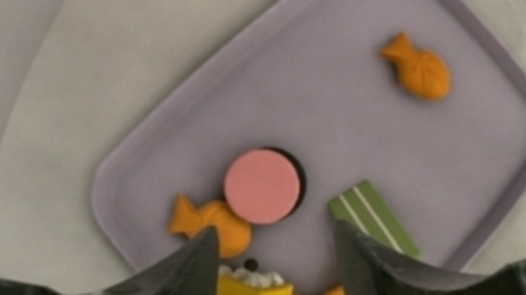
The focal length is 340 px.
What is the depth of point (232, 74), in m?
0.229
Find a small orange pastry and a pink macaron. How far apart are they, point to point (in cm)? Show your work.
Small orange pastry: at (426, 76), depth ≈ 20.7 cm
Pink macaron: at (254, 200), depth ≈ 19.7 cm
Offset in the image plane ≈ 13.8 cm
Depth offset = 20.7 − 19.7 = 1.0 cm
Total distance = √(offset in the image plane² + depth offset²) = √(13.8² + 1.0²) = 13.8 cm
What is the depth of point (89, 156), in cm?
23.0
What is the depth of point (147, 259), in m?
0.215
